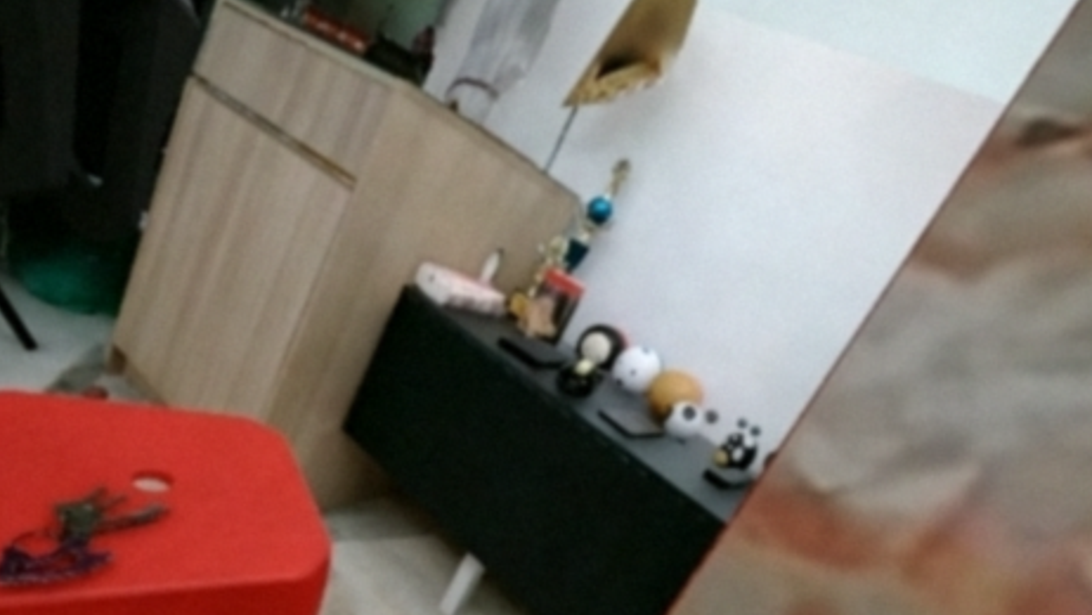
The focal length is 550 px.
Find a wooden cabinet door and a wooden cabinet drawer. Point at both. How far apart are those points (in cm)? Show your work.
Wooden cabinet door: at (221, 285), depth ~ 109.1 cm
Wooden cabinet drawer: at (329, 98), depth ~ 96.8 cm
Difference across the image ~ 41.4 cm
Depth difference = 109.1 - 96.8 = 12.3 cm
Distance = sqrt(difference across the image**2 + depth difference**2) = sqrt(41.4**2 + 12.3**2) = 43.2 cm
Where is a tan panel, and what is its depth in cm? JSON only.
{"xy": [620, 67], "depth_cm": 125.6}
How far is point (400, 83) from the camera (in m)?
0.887
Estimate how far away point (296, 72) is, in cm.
100.8
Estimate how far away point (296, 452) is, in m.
1.120
